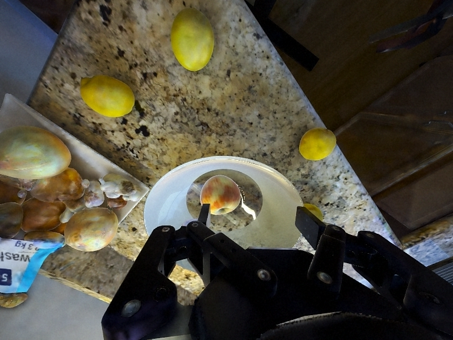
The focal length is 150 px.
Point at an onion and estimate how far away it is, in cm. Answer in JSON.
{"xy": [26, 148], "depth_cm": 23.9}
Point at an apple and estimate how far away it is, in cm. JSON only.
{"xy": [214, 194], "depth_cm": 28.0}
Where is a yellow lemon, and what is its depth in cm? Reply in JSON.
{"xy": [195, 45], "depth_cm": 20.6}
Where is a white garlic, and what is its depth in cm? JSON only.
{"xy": [119, 185], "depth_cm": 30.7}
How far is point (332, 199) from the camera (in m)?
0.38
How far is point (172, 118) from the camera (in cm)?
29.8
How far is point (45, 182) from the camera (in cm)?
29.8
